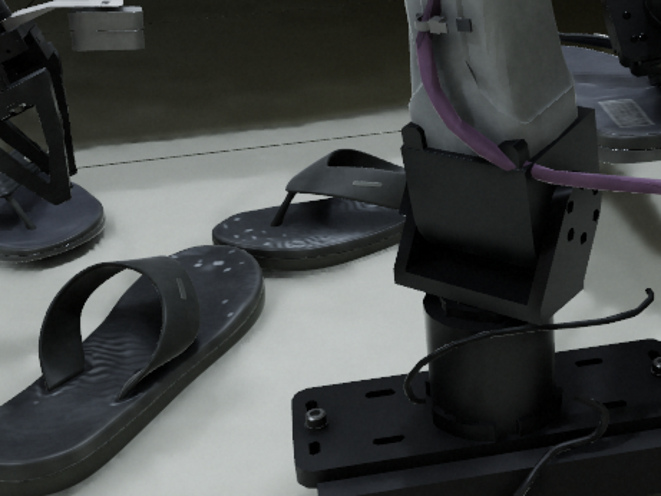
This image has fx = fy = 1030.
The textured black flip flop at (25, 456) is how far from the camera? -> 0.566 metres
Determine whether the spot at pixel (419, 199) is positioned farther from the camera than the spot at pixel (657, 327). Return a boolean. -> false
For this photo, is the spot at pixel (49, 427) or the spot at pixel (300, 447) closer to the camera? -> the spot at pixel (300, 447)
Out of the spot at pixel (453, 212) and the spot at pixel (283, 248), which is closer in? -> the spot at pixel (453, 212)
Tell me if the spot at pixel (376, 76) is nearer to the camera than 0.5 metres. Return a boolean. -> false
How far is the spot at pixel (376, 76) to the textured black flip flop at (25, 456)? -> 0.756 metres
